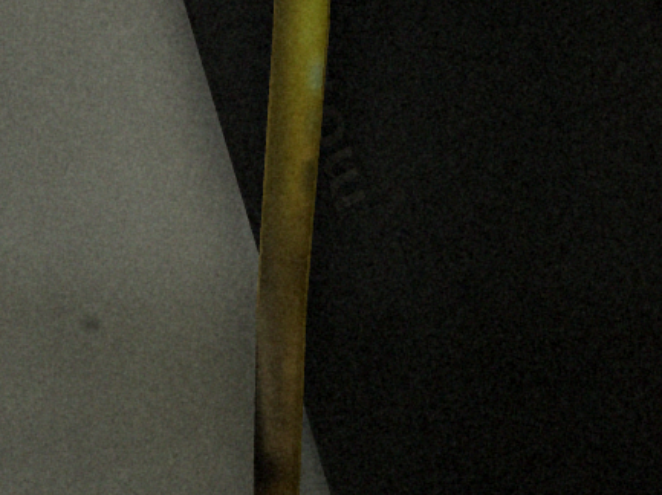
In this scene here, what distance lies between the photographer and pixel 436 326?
133 millimetres

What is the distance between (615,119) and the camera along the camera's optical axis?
0.413 feet

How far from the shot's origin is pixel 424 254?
130 millimetres

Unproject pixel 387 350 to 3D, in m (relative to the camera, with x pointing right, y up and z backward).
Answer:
(0.008, -0.014, -0.134)

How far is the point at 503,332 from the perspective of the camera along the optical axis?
13.4 centimetres

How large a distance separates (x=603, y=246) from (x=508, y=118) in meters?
0.02

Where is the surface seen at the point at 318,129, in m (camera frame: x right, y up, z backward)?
(-0.001, 0.011, -0.090)

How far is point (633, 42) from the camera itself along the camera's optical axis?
12.3 cm

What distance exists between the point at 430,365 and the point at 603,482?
0.105 feet

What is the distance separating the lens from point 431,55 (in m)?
0.12

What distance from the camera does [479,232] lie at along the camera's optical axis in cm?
12.9

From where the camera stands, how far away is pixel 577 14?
12.1cm

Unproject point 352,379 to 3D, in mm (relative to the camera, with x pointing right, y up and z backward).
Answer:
(3, -18, -135)

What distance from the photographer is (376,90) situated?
0.402 ft
